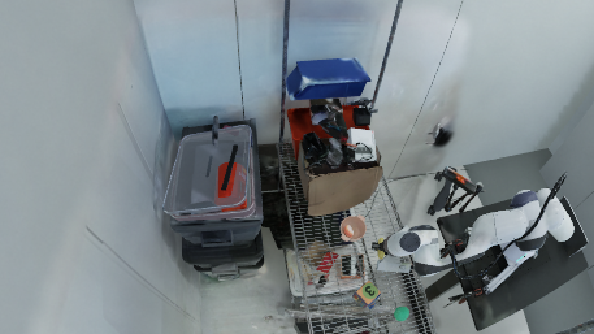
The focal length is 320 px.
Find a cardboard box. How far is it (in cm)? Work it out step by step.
Pixel: (346, 192)
Endpoints: (300, 176), (370, 196)
Span in pixels = √((370 − 300)² + (196 − 176)²) = 73 px
Actual span ≈ 36.2 cm
Depth = focal length × actual span / span in pixels = 320 × 36.2 / 73 = 158.7 cm
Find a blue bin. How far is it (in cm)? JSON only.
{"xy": [343, 81], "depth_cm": 134.1}
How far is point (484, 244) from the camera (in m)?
0.86
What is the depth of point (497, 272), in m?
1.23
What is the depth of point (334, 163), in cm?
137.4
